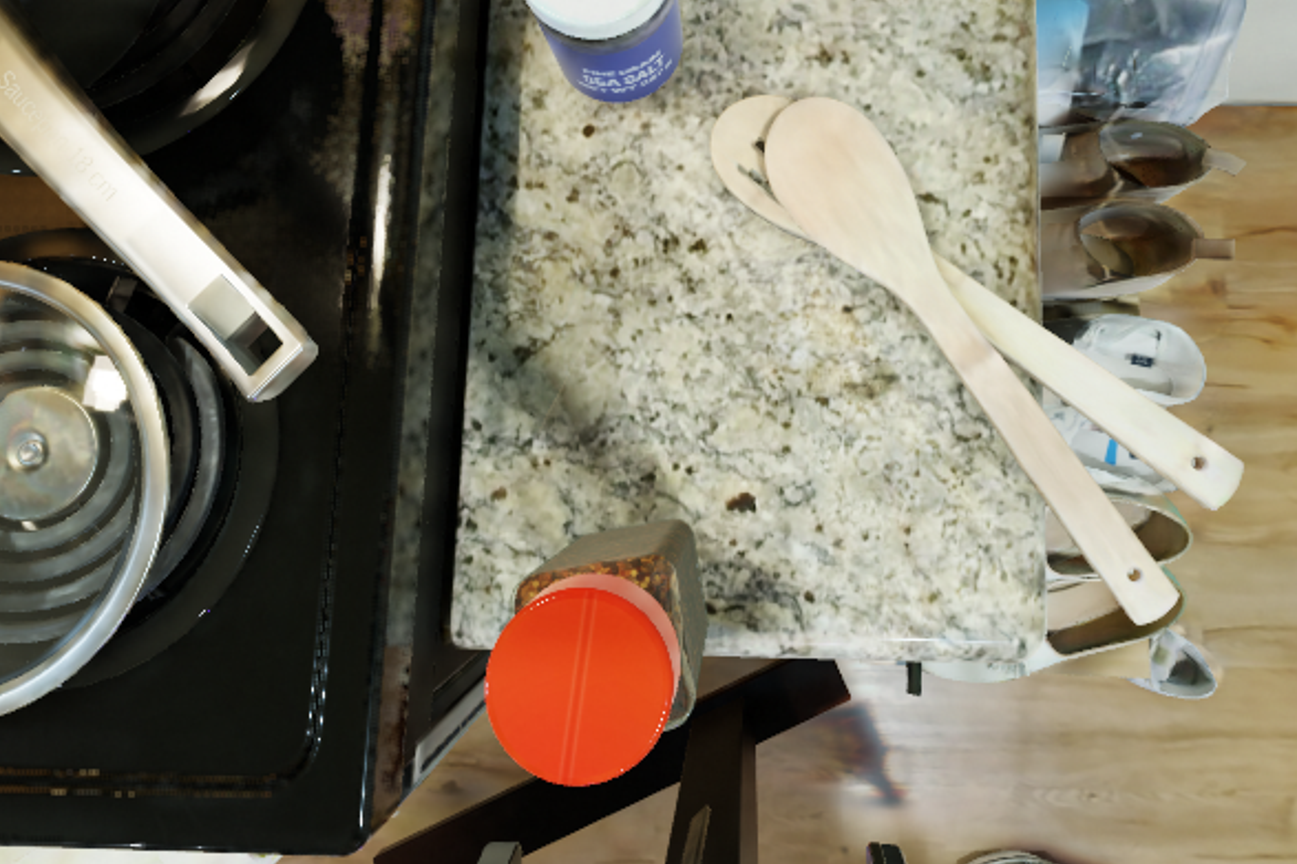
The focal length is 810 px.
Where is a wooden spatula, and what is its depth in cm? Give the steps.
Pixel: (1123, 425)
Edge pixels: (959, 302), (1234, 492)
Apparent size = sqrt((1234 - 959)^2 + (492 - 302)^2) = 334 px
Actual size: about 15.2 cm
Distance from the camera = focal length * actual size / apparent size = 810 * 15.2 / 334 = 36.9 cm
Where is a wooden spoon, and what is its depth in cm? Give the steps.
Pixel: (865, 177)
Edge pixels: (784, 110), (1176, 600)
Apparent size = sqrt((1176 - 784)^2 + (600 - 110)^2) = 628 px
Actual size: about 29.6 cm
Distance from the camera = focal length * actual size / apparent size = 810 * 29.6 / 628 = 38.2 cm
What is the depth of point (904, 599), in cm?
37.8
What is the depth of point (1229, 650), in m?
1.19
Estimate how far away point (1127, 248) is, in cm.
77.5
